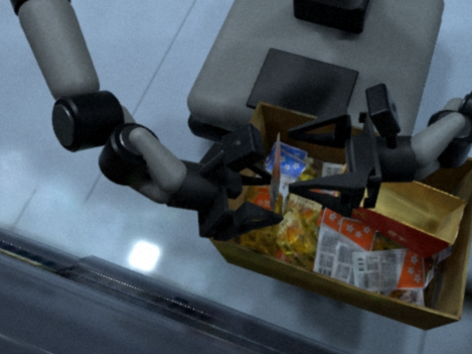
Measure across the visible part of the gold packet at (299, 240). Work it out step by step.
Physical size ≈ 5.5 cm
Edges: (284, 254), (308, 233)
Size in the image = sqrt((308 - 284)^2 + (254 - 233)^2) = 32 px
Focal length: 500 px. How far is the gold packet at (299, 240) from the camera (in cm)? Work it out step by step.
Distance from the camera = focal length * physical size / size in the image = 500 * 5.5 / 32 = 85.9 cm
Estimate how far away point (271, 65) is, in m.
1.054
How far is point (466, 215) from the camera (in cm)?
74.8
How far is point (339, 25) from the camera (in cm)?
107.9
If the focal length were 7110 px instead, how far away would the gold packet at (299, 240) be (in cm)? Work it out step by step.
Distance from the camera = focal length * physical size / size in the image = 7110 * 5.5 / 32 = 1222.0 cm
